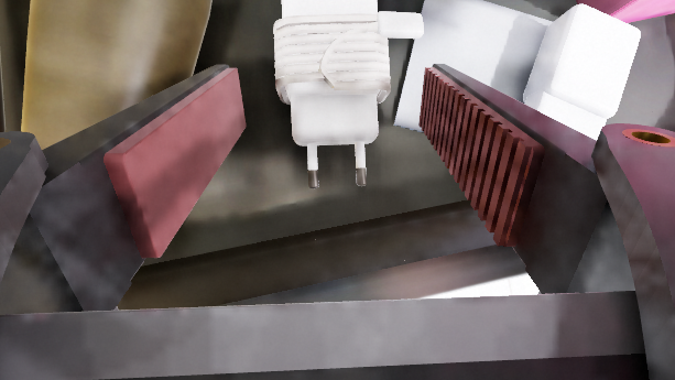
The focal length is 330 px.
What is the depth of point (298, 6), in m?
0.119
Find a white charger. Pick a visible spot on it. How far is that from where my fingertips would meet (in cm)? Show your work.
Where the fingertips would meet: at (332, 93), depth ≈ 12.2 cm
White charger: at (323, 62), depth ≈ 11.4 cm
Ahead = object depth − fingertip depth = 11.4 − 12.2 = -0.8 cm
Right of the fingertips ≈ -0.3 cm
Down from the fingertips ≈ -0.9 cm
Distance = √(ahead² + right² + down²) = √((-0.8)² + (-0.3)² + (-0.9)²) = 1.2 cm
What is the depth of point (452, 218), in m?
0.131
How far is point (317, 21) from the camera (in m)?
0.116
